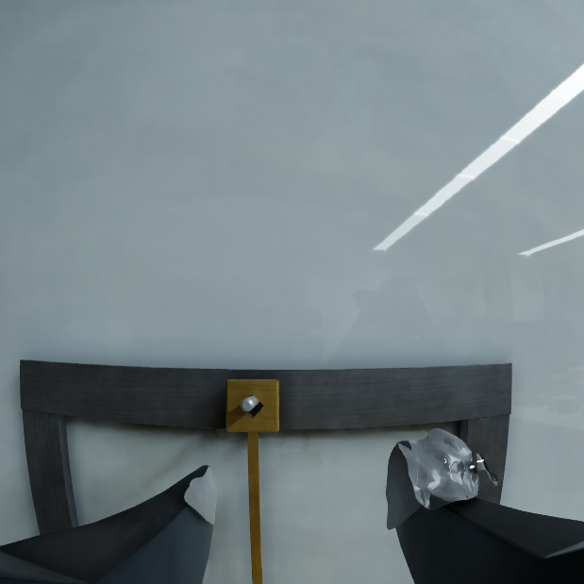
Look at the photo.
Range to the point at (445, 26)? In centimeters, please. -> About 22.9 centimeters.
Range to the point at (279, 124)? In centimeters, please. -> About 20.4 centimeters.
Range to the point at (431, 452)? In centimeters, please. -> About 6.9 centimeters.
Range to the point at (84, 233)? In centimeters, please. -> About 18.9 centimeters.
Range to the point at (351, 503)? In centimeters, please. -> About 16.8 centimeters.
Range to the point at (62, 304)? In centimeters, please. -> About 18.2 centimeters.
